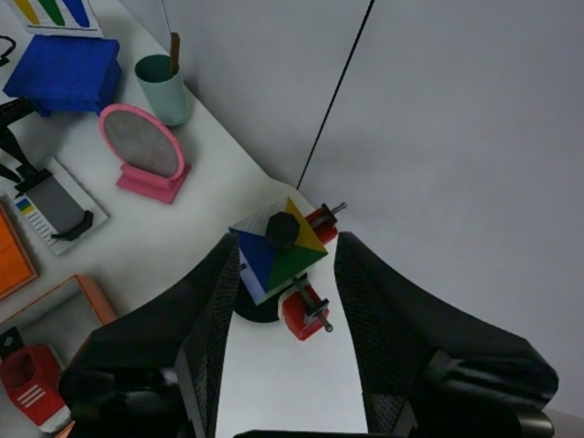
Operator: how far to the mirror near (x=139, y=140) from the fingertips
Don't use digits.
Robot: Fourteen inches.
Operator: what in-plane offset gets the end effector aligned with the shoe near (x=24, y=390) in the wrist cam view
Don't use digits.
Robot: Left by eleven inches and down by nine inches.
Operator: Quick one: in the hand's frame, is the teal cup near (x=167, y=106) up or down from the tool line, and how far? Don't use digits.
Robot: Up by one inch.
Operator: I need to know whether point (x=410, y=230) is less than 7 inches from the hand's fingertips.
Robot: No.
Operator: If the end effector should aim straight at point (x=255, y=39), what in-plane move is needed? Don't use digits.
Robot: Left by one inch and up by five inches.
Operator: Approach-axis distance from fingertips to the teal cup near (x=167, y=106), please. Don't use digits.
Robot: Fourteen inches.
Operator: State the lateral offset of the teal cup near (x=167, y=106) with respect to the gripper tips. Don't use digits.
Robot: Left by eight inches.
